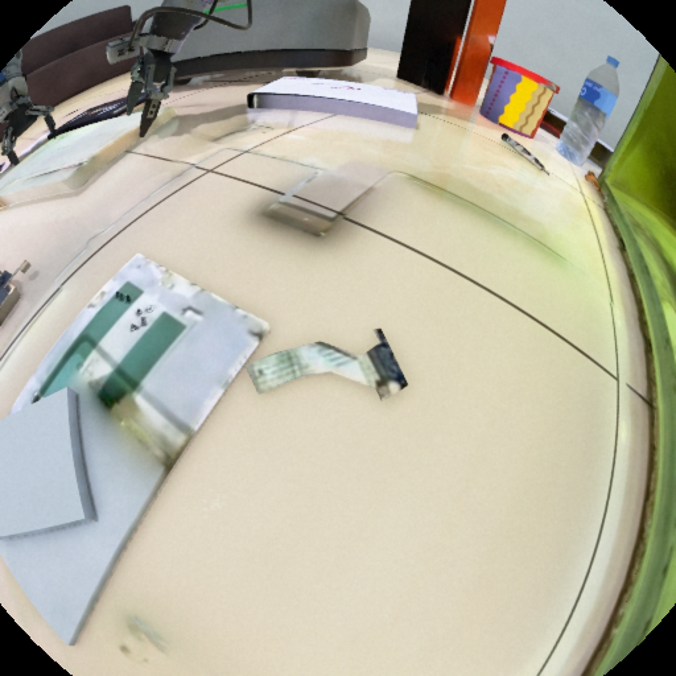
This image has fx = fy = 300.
Question: Which is at less depth: the small ribbon cable connector at pixel (x=388, y=372) or pixel (x=152, y=94)? Answer in a sentence.
Answer: The small ribbon cable connector at pixel (x=388, y=372) is nearer the lens.

Question: Pixel (x=362, y=99) farther than the white green flat rectangle at pixel (x=188, y=350) by? Tell me briefly.
Answer: By about 0.206 m.

Question: I'd like to know the distance between the striped tub at pixel (x=523, y=93) and the white green flat rectangle at pixel (x=188, y=350). Answer in a sentence.
Answer: They're about 0.755 m apart.

Question: between the white rectangular slab at pixel (x=388, y=110) and the striped tub at pixel (x=523, y=93) which is further from camera
Answer in a sentence.
Answer: The farther one is the striped tub.

